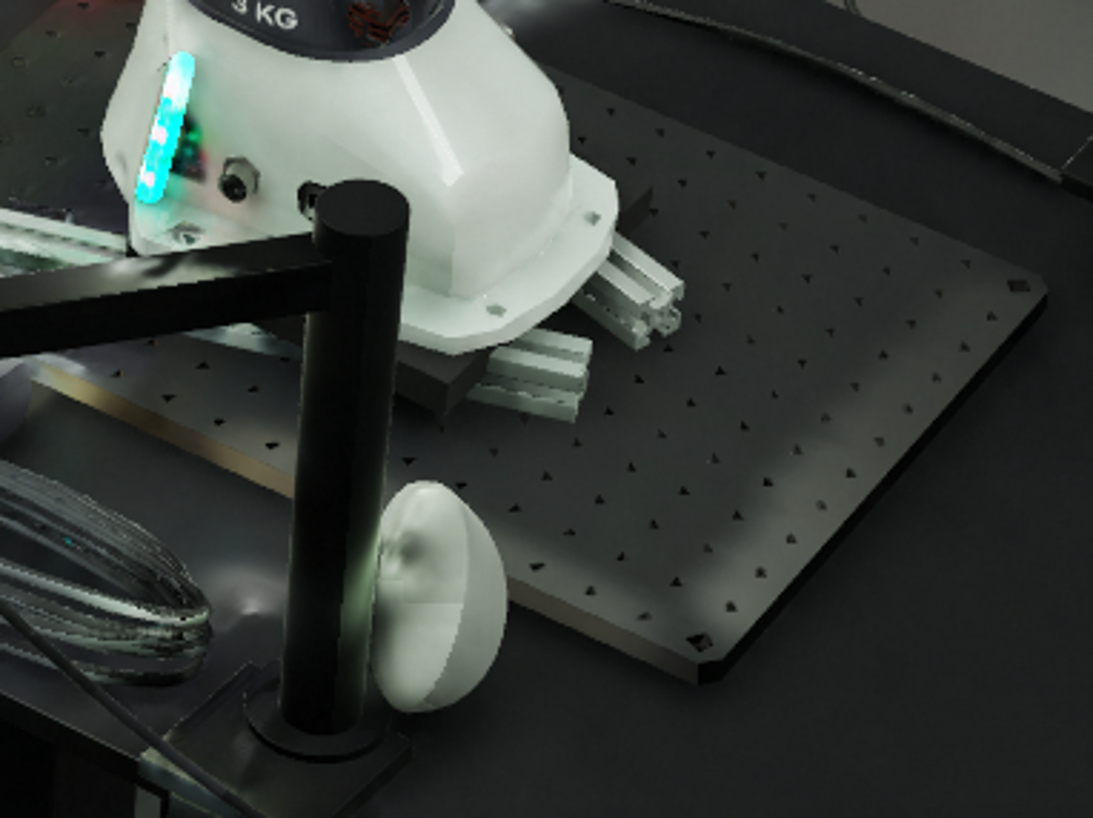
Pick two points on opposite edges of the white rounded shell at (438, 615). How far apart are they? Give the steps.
True span ≈ 8.6 cm
Opposite edges: (430, 709), (450, 489)
Span in the image = √((450 − 430)² + (709 − 489)²) = 221 px
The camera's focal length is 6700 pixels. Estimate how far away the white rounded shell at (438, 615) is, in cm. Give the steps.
Distance from the camera = focal length × true span ÷ span in the image = 6700 × 8.6 ÷ 221 = 260.7 cm
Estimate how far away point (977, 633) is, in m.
2.703
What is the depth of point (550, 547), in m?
2.704
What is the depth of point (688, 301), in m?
2.835
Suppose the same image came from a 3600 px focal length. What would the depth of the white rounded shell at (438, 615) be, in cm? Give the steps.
Distance from the camera = focal length × true span ÷ span in the image = 3600 × 8.6 ÷ 221 = 140.1 cm
